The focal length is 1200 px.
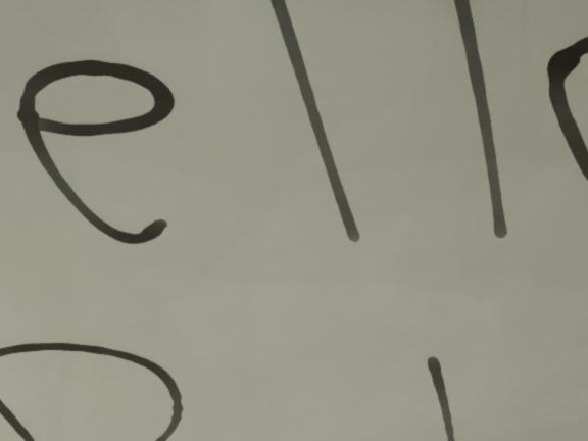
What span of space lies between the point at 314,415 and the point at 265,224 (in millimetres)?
72

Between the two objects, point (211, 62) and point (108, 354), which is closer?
point (211, 62)

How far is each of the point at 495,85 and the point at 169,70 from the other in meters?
0.053

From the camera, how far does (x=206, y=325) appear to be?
0.250 metres

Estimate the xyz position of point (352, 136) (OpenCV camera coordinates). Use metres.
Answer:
(0.010, -0.014, 0.204)

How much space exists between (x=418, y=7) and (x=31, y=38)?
0.197 ft

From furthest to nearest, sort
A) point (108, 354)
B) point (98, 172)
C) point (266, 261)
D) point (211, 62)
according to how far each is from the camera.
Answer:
point (108, 354), point (266, 261), point (98, 172), point (211, 62)

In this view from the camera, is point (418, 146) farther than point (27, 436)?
No

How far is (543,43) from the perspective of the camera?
0.616ft

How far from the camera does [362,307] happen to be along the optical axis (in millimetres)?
245

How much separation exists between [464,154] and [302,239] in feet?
0.121

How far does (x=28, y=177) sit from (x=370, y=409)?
4.11 inches

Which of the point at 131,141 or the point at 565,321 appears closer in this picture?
the point at 131,141

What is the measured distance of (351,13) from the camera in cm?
18.3

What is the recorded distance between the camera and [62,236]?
0.226 meters

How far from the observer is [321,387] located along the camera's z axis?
269 millimetres

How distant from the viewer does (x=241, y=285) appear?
239 mm

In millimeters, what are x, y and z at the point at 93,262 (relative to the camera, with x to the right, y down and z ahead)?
(-39, 8, 233)

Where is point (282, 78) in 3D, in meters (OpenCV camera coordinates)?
(-0.002, -0.023, 0.194)

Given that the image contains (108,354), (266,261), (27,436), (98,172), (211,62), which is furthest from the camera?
(27,436)

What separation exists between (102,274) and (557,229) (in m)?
0.088

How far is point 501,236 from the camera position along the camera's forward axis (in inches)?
8.87

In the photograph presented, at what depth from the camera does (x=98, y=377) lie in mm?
266
